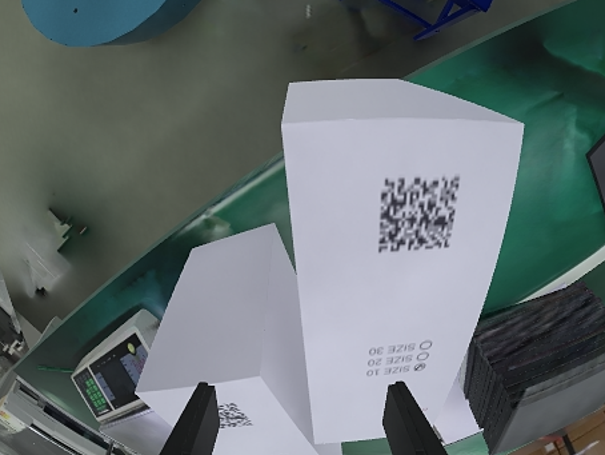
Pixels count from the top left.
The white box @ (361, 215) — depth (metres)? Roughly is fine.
0.15 metres.

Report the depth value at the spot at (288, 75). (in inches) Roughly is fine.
39 inches.

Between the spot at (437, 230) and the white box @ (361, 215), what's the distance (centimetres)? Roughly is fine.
4 centimetres.

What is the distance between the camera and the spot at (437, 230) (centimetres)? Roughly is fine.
15 centimetres.

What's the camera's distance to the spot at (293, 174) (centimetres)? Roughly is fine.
14 centimetres.

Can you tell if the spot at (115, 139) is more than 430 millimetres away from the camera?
Yes.

